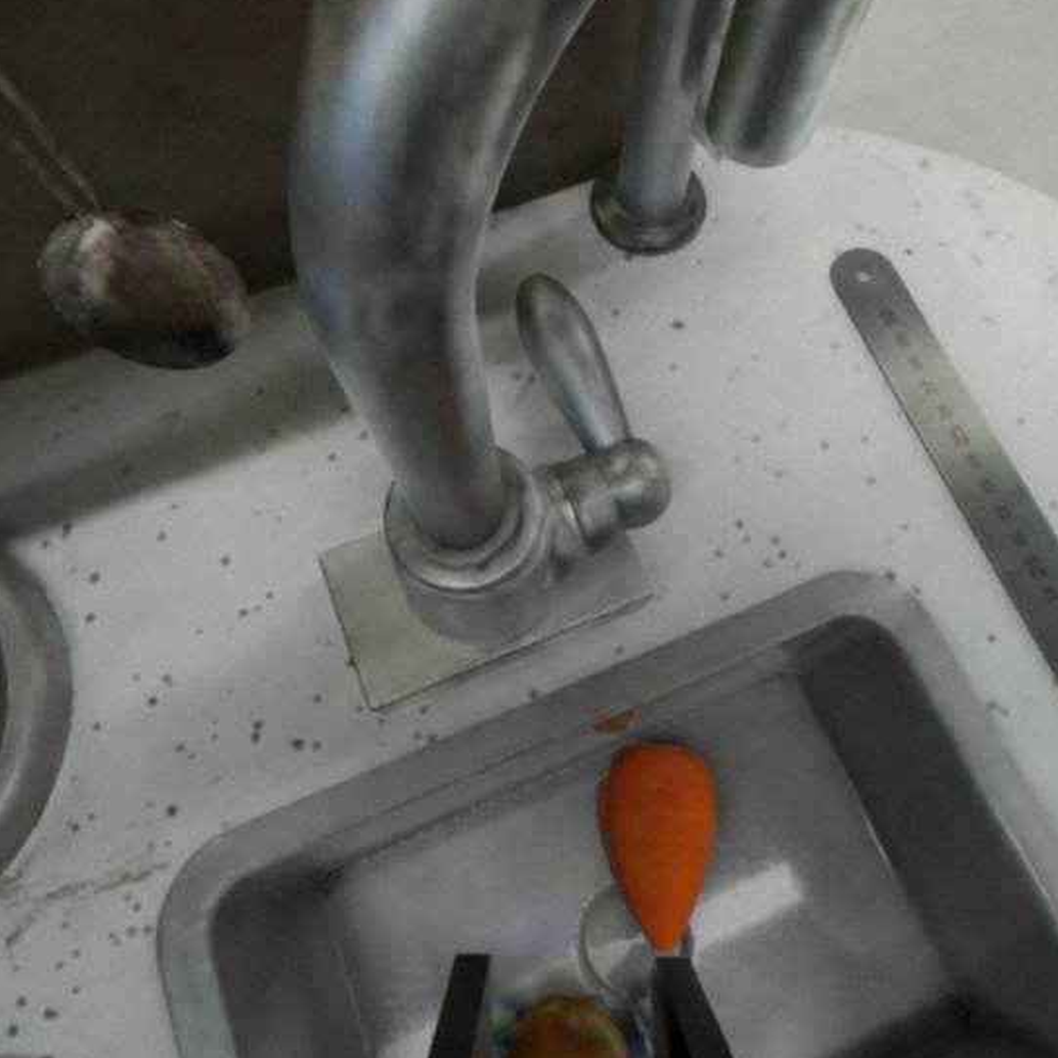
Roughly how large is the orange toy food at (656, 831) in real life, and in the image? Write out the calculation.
Actual size ~ 7.2 cm
Edge pixels: (656, 745), (656, 950)
Size in pixels = 950 - 745 = 205 px
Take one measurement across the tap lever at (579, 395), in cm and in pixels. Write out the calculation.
Actual size ~ 7.5 cm
Edge pixels: (526, 277), (638, 527)
Size in pixels = sqrt((638 - 526)**2 + (527 - 277)**2) = 274 px
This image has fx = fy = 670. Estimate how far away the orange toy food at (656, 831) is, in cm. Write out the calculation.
Depth = focal length * actual size / size in pixels = 670 * 7.2 / 205 = 23.5 cm
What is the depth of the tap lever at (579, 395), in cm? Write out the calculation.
Depth = focal length * actual size / size in pixels = 670 * 7.5 / 274 = 18.3 cm
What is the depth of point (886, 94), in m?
1.00
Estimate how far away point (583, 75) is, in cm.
21.7
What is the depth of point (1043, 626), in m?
0.21
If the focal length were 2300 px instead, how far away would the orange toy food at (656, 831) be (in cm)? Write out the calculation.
Depth = focal length * actual size / size in pixels = 2300 * 7.2 / 205 = 80.8 cm
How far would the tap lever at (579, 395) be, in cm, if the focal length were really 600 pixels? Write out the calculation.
Depth = focal length * actual size / size in pixels = 600 * 7.5 / 274 = 16.4 cm
